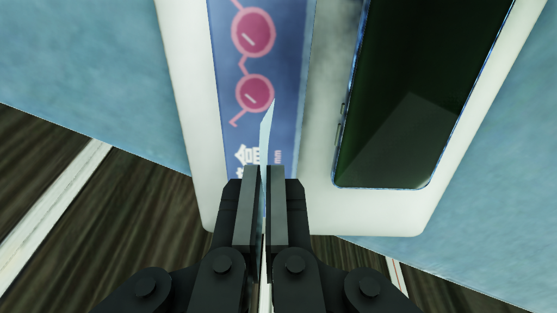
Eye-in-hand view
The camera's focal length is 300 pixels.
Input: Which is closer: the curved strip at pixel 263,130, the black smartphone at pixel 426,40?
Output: the curved strip
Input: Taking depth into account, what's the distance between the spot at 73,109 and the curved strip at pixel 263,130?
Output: 196mm
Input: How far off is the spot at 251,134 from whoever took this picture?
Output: 169mm
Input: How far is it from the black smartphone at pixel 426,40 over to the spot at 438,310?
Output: 1068mm
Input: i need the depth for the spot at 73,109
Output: 221mm
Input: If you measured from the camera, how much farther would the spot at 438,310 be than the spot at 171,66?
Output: 781mm
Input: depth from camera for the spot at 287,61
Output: 142mm
